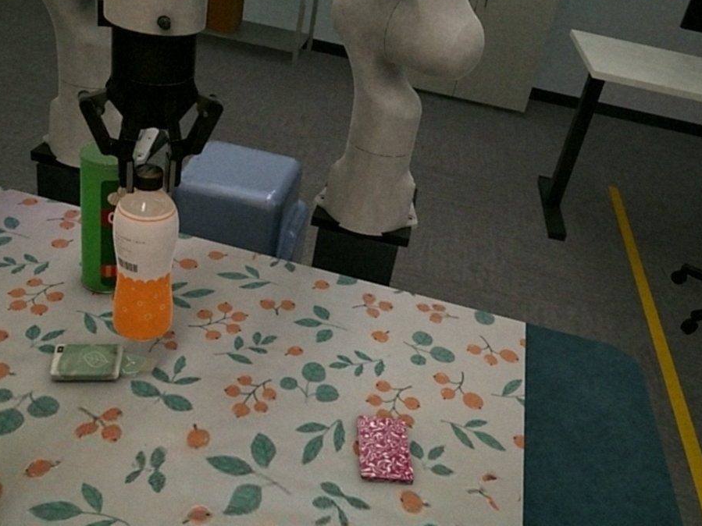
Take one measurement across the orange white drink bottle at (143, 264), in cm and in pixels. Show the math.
True span ≈ 5.6 cm
Edges: (117, 264), (171, 264)
Span in pixels = 171 - 117 = 54 px
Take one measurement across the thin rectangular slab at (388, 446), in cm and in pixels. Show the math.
True span ≈ 5.7 cm
Edges: (359, 449), (408, 445)
Span in pixels = √((408 - 359)² + (449 - 445)²) = 49 px
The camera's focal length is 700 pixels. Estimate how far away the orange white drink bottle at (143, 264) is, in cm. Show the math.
Depth = focal length · true span / span in pixels = 700 · 5.6 / 54 = 72.6 cm
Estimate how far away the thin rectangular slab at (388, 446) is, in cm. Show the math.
Depth = focal length · true span / span in pixels = 700 · 5.7 / 49 = 81.4 cm
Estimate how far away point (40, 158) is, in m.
1.214
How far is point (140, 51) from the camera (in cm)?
60.8
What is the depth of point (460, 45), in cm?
99.7
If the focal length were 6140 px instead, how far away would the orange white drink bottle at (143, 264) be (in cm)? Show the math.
Depth = focal length · true span / span in pixels = 6140 · 5.6 / 54 = 636.7 cm
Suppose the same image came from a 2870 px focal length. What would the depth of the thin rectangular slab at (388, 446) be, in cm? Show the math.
Depth = focal length · true span / span in pixels = 2870 · 5.7 / 49 = 333.9 cm
